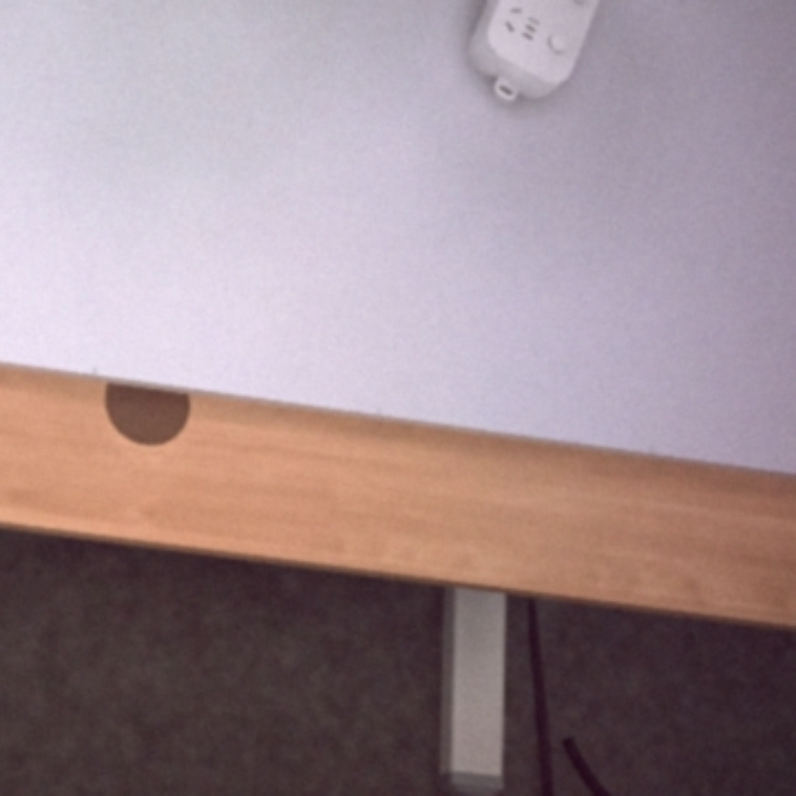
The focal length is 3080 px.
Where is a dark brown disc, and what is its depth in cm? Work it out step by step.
Pixel: (162, 416)
Opposite edges: (106, 410), (186, 422)
Span in the image = sqrt((186 - 106)^2 + (422 - 410)^2) = 81 px
True span: about 5.5 cm
Depth = focal length * true span / span in the image = 3080 * 5.5 / 81 = 209.1 cm
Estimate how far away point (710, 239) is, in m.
2.165
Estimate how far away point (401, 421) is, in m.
2.063
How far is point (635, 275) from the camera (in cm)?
214.0
